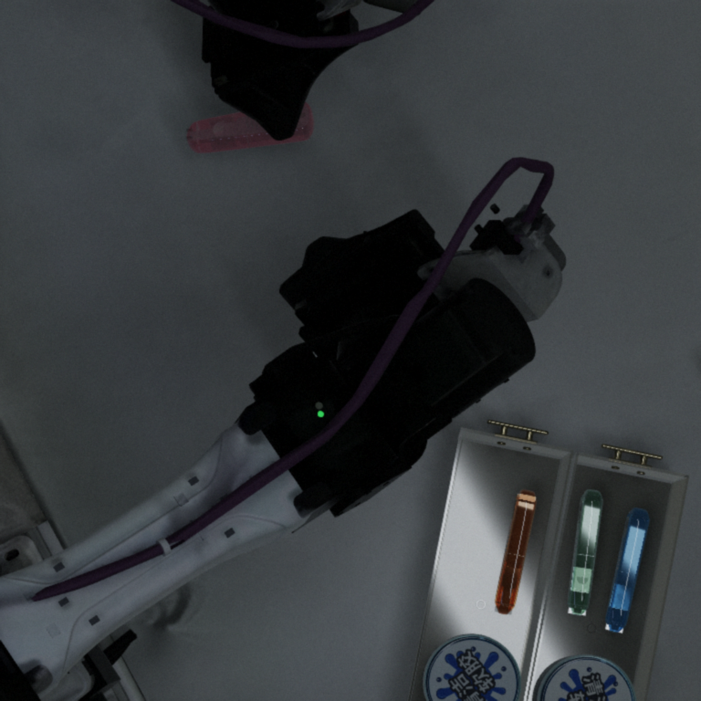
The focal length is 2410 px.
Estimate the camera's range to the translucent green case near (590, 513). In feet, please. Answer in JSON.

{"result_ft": 5.5}

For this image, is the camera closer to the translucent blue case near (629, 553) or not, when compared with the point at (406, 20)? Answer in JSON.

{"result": false}

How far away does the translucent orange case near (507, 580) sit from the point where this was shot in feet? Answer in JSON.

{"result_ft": 5.5}

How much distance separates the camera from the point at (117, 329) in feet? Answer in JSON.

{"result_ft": 5.6}

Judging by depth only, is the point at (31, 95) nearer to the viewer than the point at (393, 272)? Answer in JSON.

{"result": false}

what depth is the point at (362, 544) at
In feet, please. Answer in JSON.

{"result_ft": 5.6}

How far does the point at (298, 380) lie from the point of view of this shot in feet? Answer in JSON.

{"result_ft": 4.3}

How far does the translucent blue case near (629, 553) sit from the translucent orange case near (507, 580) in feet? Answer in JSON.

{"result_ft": 0.3}

